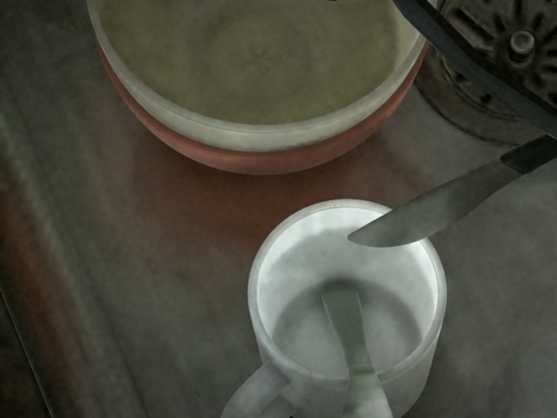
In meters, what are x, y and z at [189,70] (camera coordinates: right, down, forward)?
(-0.041, -0.063, 0.835)

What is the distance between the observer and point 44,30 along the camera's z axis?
0.877 meters

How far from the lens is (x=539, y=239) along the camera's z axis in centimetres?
83.3

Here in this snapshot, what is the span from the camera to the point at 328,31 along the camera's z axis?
0.845 m

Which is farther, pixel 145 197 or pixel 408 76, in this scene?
pixel 145 197

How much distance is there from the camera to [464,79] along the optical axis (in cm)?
87.7

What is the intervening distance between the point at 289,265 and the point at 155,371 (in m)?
0.085

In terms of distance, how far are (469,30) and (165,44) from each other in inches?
6.12

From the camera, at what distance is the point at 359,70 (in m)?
0.827

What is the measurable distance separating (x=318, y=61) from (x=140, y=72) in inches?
3.36

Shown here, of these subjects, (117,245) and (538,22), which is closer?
(117,245)

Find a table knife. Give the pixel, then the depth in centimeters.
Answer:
[492, 178], 61.5 centimeters

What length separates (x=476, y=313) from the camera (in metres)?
0.820

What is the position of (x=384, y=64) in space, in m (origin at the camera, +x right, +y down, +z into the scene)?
(0.047, -0.064, 0.815)

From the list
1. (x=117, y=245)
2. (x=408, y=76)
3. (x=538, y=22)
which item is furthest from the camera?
(x=538, y=22)

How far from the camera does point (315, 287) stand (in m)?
0.813

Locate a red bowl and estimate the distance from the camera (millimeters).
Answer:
(297, 159), 775 millimeters

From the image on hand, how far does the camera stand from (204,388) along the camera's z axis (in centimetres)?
80.9

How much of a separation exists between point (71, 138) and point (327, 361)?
0.534ft
